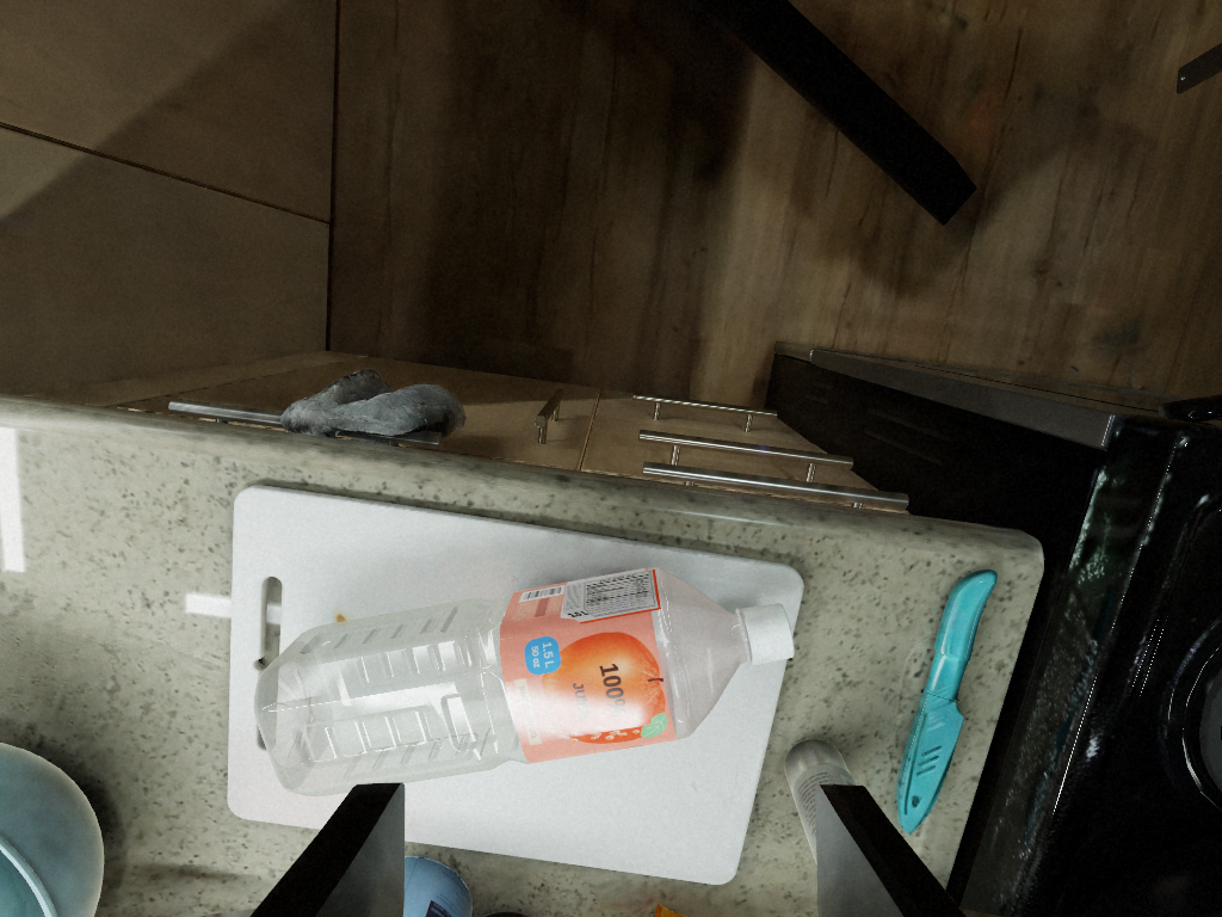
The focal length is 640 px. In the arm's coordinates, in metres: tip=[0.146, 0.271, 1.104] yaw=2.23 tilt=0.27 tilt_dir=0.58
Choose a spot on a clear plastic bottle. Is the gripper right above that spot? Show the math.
Clear plastic bottle: at (611, 645)
Going straight down, the gripper lands at: (622, 357)
Error right in the picture: about -0.003 m
Error up in the picture: about -0.087 m
Picture right, in the arm's axes = (cos(yaw), sin(yaw)) = (cos(2.23), sin(2.23)) = (-0.612, 0.790)
Picture up, in the arm's axes = (-sin(yaw), cos(yaw)) = (-0.790, -0.612)
Move = error right * picture right + error up * picture up = -0.003 * (-0.612, 0.790) + (-0.087) * (-0.790, -0.612) = (0.071, 0.051) m
Target = tip + move = (0.146, 0.271) + (0.071, 0.051) = (0.217, 0.322) m
Length of the move = sqrt(0.071^2 + 0.051^2) = 0.087 m
Lined up (within 0.02 m)? 0.087 >= 0.02, so no
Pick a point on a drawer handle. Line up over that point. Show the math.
Drawer handle: at (797, 490)
Going straight down, the gripper lands at: (622, 357)
Error right in the picture: about 0.135 m
Error up in the picture: about -0.051 m
Picture right, in the arm's axes = (cos(yaw), sin(yaw)) = (cos(2.23), sin(2.23)) = (-0.612, 0.790)
Picture up, in the arm's axes = (-sin(yaw), cos(yaw)) = (-0.790, -0.612)
Move = error right * picture right + error up * picture up = 0.135 * (-0.612, 0.790) + (-0.051) * (-0.790, -0.612) = (-0.042, 0.138) m
Target = tip + move = (0.146, 0.271) + (-0.042, 0.138) = (0.104, 0.409) m
Length of the move = sqrt((-0.042)^2 + 0.138^2) = 0.144 m
Lined up before moving (within 0.02 m)? 0.144 >= 0.02, so no
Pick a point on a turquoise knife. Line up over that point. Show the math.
Turquoise knife: at (975, 584)
Going straight down, the gripper lands at: (622, 357)
Error right in the picture: about 0.224 m
Error up in the picture: about -0.085 m
Picture right, in the arm's axes = (cos(yaw), sin(yaw)) = (cos(2.23), sin(2.23)) = (-0.612, 0.790)
Picture up, in the arm's axes = (-sin(yaw), cos(yaw)) = (-0.790, -0.612)
Move = error right * picture right + error up * picture up = 0.224 * (-0.612, 0.790) + (-0.085) * (-0.790, -0.612) = (-0.070, 0.229) m
Target = tip + move = (0.146, 0.271) + (-0.070, 0.229) = (0.076, 0.500) m
Length of the move = sqrt((-0.070)^2 + 0.229^2) = 0.239 m
Lined up before moving (within 0.02 m)? 0.239 >= 0.02, so no
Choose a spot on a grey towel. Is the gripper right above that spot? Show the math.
Grey towel: at (417, 402)
Going straight down, the gripper lands at: (622, 357)
Error right in the picture: about -0.160 m
Error up in the picture: about 0.014 m (measured in the arm's xy plane; from this camera angle, the point appears below the landing spot)
Picture right, in the arm's axes = (cos(yaw), sin(yaw)) = (cos(2.23), sin(2.23)) = (-0.612, 0.790)
Picture up, in the arm's axes = (-sin(yaw), cos(yaw)) = (-0.790, -0.612)
Move = error right * picture right + error up * picture up = -0.160 * (-0.612, 0.790) + 0.014 * (-0.790, -0.612) = (0.087, -0.135) m
Target = tip + move = (0.146, 0.271) + (0.087, -0.135) = (0.233, 0.136) m
Length of the move = sqrt(0.087^2 + (-0.135)^2) = 0.161 m
Lined up (within 0.02 m)? 0.161 >= 0.02, so no
